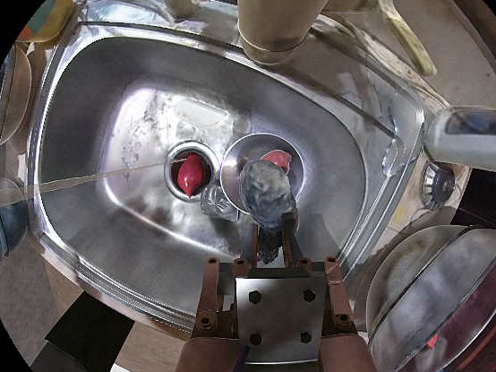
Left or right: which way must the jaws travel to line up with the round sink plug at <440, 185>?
It's right for the round sink plug at <440, 185>.

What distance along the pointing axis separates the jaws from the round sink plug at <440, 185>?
That'd be 0.7 in.

